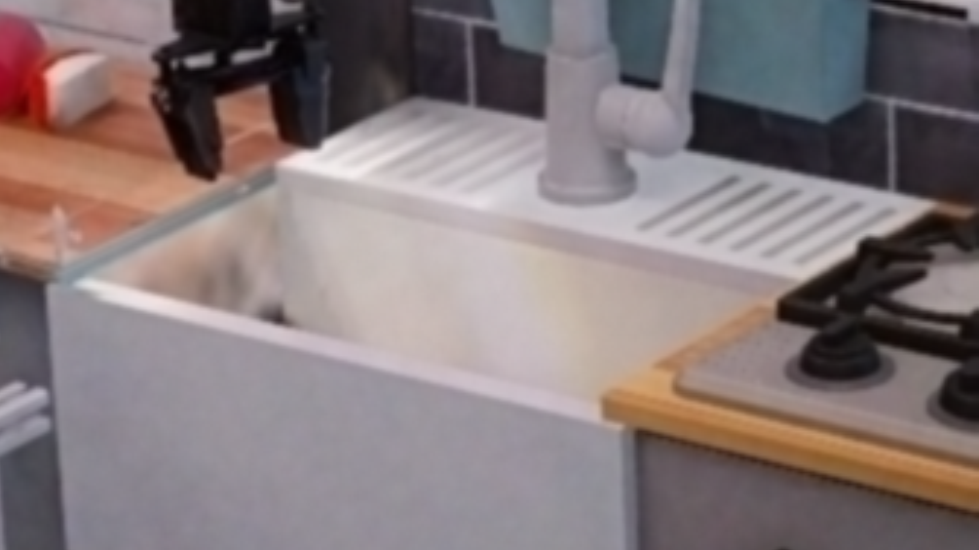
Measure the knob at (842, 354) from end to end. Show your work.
True size ≈ 3.1 cm
Edge pixels: (809, 376), (867, 338)
Size in the image = sqrt((867 - 809)^2 + (376 - 338)^2) = 69 px
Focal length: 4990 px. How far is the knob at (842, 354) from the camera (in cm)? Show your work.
Distance = focal length * true size / size in the image = 4990 * 3.1 / 69 = 224.2 cm
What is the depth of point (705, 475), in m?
2.18
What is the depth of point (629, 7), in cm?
243.1
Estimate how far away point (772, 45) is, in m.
2.38
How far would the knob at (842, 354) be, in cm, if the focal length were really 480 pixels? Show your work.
Distance = focal length * true size / size in the image = 480 * 3.1 / 69 = 21.6 cm
